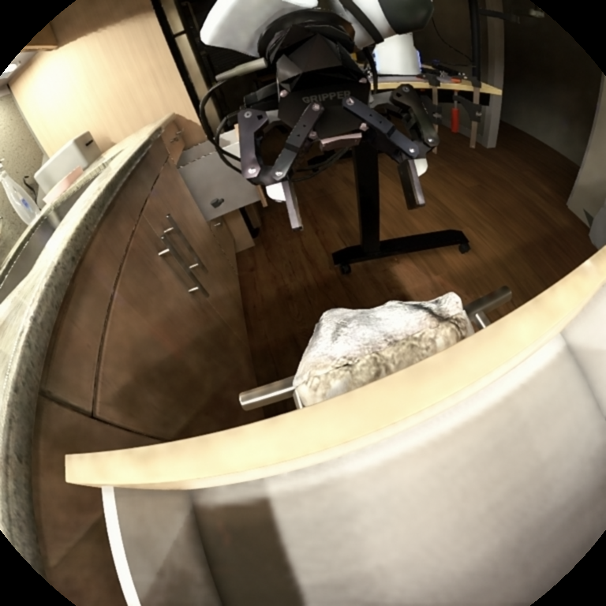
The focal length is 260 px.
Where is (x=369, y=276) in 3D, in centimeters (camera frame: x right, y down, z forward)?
(30.3, -12.0, 115.7)

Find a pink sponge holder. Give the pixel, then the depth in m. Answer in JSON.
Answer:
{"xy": [66, 181], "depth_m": 0.506}

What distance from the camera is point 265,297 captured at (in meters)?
1.22

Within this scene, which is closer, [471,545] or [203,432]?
[471,545]

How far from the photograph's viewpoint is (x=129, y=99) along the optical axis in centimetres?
64.7

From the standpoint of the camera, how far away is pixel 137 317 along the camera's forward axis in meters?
0.35

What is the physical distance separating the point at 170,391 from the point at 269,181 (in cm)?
35.0

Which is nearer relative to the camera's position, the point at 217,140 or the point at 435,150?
the point at 217,140

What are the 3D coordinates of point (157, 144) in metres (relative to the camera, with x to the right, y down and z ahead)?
(-0.432, -0.472, 0.589)

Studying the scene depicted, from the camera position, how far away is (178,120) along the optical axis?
2.643 feet

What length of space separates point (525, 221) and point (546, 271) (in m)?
0.42

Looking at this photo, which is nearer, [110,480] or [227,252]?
[110,480]

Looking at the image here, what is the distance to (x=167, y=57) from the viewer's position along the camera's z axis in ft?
1.90

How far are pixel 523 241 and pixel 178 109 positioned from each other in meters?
1.82

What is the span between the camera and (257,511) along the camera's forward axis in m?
0.14

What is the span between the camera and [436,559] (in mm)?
95

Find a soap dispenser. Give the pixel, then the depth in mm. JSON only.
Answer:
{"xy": [24, 208], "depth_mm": 427}

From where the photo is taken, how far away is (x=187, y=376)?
43.5 centimetres

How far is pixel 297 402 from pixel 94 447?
0.744 feet
